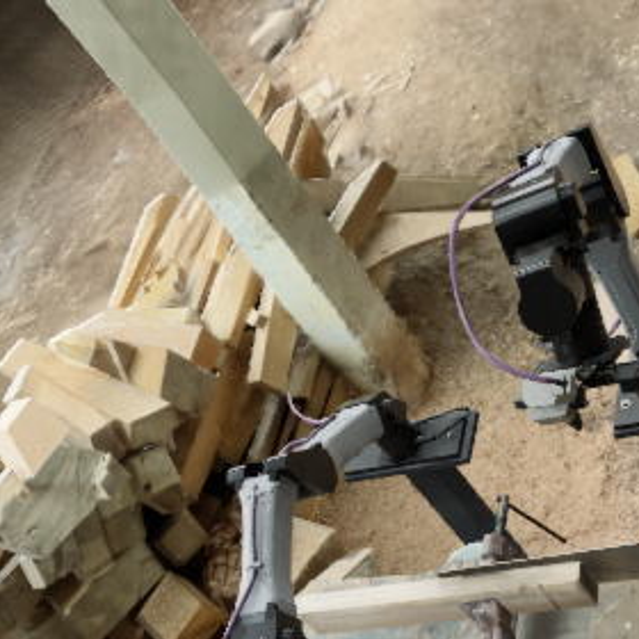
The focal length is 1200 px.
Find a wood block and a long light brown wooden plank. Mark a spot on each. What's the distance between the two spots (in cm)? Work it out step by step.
Wood block: pixel (30, 421), depth ≈ 191.8 cm
Long light brown wooden plank: pixel (551, 594), depth ≈ 149.0 cm
Difference in the image plane ≈ 79.7 cm
Depth difference = 191.8 - 149.0 = 42.8 cm
Distance = √(difference in the image plane² + depth difference²) = √(79.7² + 42.8²) = 90.5 cm
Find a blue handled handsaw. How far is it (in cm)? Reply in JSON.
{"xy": [624, 562], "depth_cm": 145.3}
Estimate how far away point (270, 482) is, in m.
1.501
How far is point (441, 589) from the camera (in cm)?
155.4
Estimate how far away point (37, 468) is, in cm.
191.6
